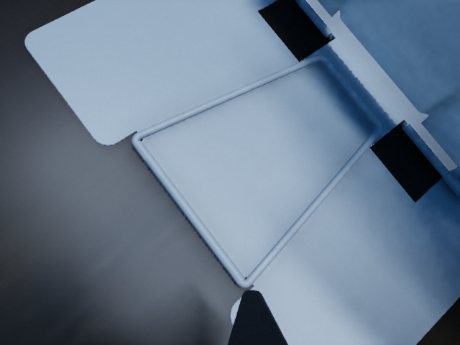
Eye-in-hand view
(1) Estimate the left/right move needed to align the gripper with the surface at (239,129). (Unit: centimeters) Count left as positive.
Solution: 0.2
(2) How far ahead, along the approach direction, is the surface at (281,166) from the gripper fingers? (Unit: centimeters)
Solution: 7.9
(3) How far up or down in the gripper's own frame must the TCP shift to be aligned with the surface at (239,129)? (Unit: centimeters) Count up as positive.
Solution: 1.5
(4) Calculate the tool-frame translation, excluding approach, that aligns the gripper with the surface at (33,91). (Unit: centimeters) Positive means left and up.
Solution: [9.0, 3.4]
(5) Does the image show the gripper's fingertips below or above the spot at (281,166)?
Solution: below
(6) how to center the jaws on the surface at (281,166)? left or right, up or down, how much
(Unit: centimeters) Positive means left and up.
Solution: [-1.7, 0.1]
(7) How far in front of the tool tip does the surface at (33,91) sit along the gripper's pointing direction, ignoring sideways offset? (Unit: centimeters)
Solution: 8.5
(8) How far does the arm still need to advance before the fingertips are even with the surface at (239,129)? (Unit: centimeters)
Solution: 8.8
